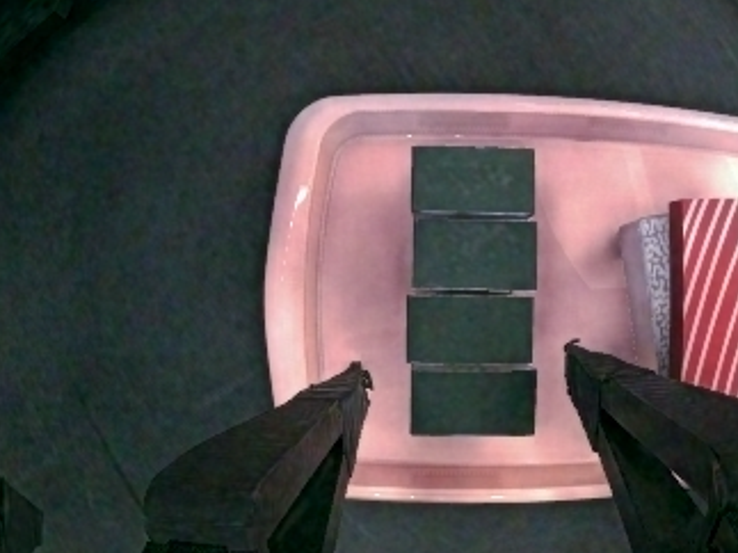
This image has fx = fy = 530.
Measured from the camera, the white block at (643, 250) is 16.3 centimetres away.
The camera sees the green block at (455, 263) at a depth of 15.6 centimetres.
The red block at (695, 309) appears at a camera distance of 14.8 centimetres.
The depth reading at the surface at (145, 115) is 21.4 centimetres.
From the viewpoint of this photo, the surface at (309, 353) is 19.2 centimetres away.
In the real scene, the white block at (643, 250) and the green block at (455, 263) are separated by 6.8 centimetres, point to point.
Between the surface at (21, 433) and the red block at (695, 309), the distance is 29.6 centimetres.
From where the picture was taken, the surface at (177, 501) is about 7.4 centimetres away.
